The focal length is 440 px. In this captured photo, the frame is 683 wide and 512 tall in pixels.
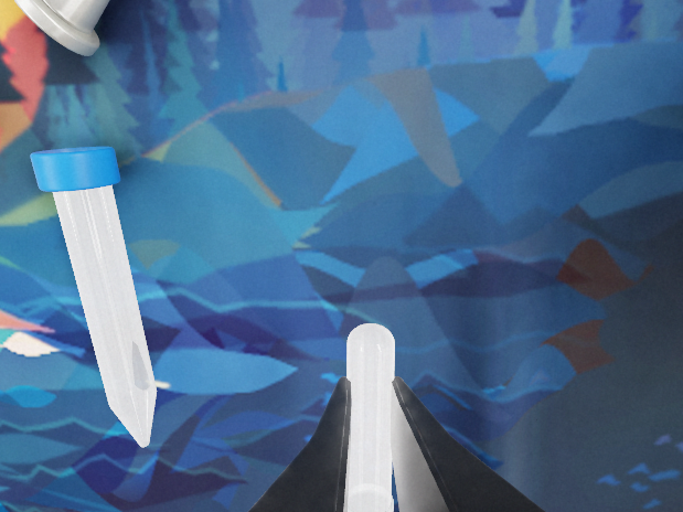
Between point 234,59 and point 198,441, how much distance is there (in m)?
0.14

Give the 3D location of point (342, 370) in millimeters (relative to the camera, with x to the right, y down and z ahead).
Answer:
(0, 43, 166)

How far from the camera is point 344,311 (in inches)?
6.25

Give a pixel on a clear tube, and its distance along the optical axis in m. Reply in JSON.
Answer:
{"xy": [98, 236], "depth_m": 0.137}

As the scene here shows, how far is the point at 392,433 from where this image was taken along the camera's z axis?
0.11m

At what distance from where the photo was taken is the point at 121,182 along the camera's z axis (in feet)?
0.48

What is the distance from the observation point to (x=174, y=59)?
13.6cm

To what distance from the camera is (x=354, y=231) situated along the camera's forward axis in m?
0.15

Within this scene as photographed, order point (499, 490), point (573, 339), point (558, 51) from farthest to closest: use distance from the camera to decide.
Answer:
point (573, 339) → point (558, 51) → point (499, 490)

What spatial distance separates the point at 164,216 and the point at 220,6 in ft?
0.23

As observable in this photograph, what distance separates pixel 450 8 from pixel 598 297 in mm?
108

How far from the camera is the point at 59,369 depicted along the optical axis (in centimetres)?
17.0

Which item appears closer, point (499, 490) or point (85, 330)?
point (499, 490)

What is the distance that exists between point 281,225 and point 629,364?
137 millimetres

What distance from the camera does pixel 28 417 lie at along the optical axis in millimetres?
177

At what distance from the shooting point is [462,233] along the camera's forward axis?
5.75 inches

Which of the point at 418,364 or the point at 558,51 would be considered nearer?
the point at 558,51

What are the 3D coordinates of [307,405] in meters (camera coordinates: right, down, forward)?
(-0.013, 0.058, 0.171)
